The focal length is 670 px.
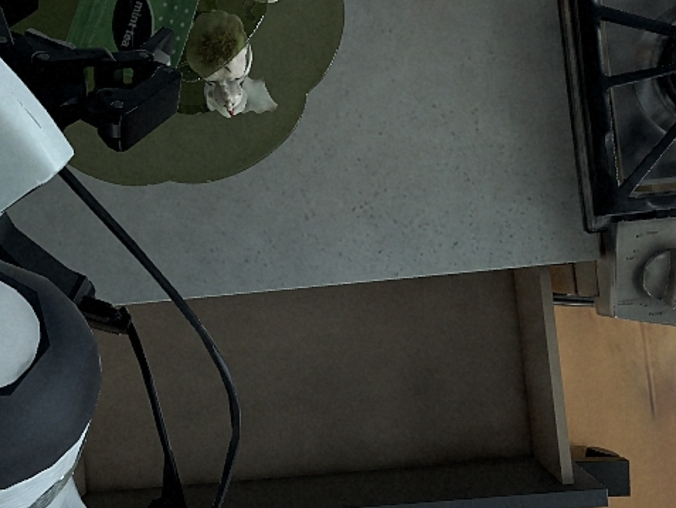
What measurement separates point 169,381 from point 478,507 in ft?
1.369

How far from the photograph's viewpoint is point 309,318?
2.919 ft

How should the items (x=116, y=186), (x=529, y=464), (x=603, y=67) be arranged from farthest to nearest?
(x=529, y=464), (x=116, y=186), (x=603, y=67)

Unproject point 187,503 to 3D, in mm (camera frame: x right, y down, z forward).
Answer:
(-182, 301, 808)

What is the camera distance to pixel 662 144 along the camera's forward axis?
0.660 m

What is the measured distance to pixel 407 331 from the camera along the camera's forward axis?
88.9 centimetres

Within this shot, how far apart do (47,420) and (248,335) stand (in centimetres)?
67.7

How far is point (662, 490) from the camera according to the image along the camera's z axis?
1595 millimetres

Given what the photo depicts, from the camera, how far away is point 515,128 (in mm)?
707

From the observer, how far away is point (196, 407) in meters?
0.887

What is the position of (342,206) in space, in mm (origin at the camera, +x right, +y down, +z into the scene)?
(4, -50, 705)

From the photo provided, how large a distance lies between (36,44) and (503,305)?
673mm

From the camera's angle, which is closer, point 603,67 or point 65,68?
point 65,68

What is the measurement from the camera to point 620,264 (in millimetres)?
682

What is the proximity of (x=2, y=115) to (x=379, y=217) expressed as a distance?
0.487 meters

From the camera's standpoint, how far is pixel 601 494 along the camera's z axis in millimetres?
748

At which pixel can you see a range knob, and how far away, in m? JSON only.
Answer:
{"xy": [668, 270], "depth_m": 0.671}

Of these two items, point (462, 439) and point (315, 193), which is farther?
point (462, 439)
